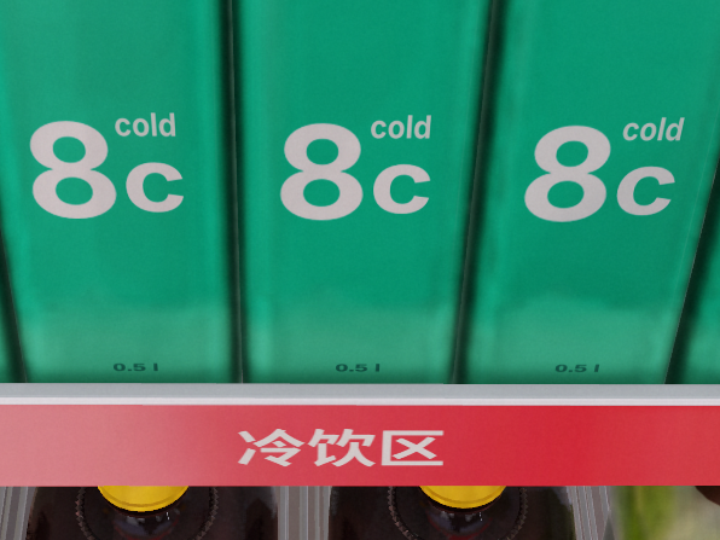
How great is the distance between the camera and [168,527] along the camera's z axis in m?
0.536

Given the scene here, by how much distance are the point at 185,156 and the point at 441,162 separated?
0.057m

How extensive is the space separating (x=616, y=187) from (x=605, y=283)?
32mm

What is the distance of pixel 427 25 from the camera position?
0.363 metres

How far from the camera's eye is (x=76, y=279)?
41.6 cm

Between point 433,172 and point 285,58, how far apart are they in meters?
0.046

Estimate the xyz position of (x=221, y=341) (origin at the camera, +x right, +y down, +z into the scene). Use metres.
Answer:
(-0.034, 0.018, 0.435)

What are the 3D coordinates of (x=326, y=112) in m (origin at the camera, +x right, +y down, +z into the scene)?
(-0.007, -0.034, 0.380)

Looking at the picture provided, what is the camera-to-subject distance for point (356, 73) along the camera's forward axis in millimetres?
371

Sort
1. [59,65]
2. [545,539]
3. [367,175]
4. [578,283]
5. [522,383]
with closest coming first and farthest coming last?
[59,65]
[367,175]
[578,283]
[522,383]
[545,539]

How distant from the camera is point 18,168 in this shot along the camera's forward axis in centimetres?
39.0

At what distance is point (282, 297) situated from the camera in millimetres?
422

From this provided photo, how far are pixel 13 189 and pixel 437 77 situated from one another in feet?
0.327

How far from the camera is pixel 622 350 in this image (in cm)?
43.9

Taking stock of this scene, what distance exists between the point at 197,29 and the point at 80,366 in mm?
113

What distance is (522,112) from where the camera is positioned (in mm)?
381

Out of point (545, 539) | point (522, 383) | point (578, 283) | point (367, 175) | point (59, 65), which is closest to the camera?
point (59, 65)

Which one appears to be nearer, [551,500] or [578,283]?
[578,283]

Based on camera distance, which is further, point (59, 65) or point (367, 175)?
point (367, 175)

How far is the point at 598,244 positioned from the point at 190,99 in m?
0.104

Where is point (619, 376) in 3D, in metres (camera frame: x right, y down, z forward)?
(0.066, 0.027, 0.447)

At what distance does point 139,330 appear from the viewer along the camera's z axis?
43.0 centimetres

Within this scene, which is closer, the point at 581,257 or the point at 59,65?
the point at 59,65
